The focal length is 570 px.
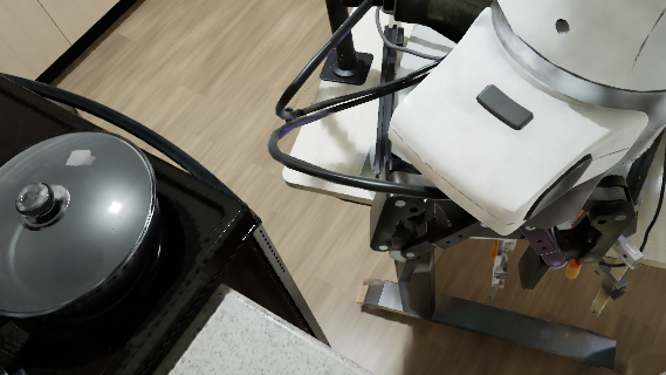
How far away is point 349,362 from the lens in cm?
71.2

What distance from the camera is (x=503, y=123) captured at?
0.20m

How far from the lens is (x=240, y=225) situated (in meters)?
0.79

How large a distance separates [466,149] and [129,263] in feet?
1.92

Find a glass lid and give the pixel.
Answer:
[86,199]

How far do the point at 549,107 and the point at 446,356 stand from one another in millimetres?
1443

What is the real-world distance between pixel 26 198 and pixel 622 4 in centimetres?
70.1

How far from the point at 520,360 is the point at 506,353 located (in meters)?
0.04

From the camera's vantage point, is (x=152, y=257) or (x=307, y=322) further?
(x=307, y=322)

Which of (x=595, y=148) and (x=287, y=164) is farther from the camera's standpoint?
(x=287, y=164)

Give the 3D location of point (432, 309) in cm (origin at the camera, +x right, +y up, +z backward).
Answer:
(26.4, -32.4, -148.9)

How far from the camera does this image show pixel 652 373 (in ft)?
4.70

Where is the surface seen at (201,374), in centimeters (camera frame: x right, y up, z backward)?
(-16.9, -24.1, -73.4)

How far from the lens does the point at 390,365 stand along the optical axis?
1553mm

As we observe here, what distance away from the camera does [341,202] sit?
73.02 inches

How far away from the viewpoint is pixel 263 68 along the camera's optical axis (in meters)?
2.23

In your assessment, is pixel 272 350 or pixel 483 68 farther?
pixel 272 350

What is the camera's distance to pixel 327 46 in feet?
0.94
